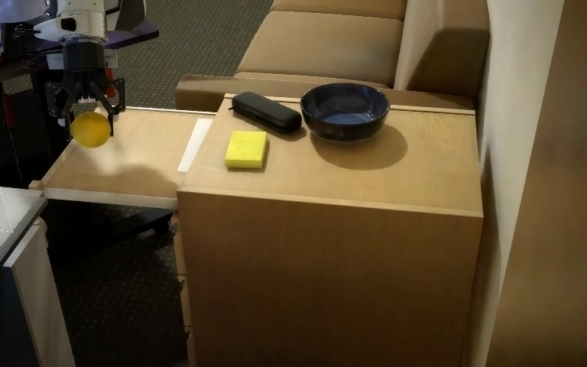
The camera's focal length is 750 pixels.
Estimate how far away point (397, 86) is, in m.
2.27
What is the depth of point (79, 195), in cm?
146.2
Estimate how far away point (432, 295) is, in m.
1.44
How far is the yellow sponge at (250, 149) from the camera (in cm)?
146.1
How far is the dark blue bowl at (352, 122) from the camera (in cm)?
150.9
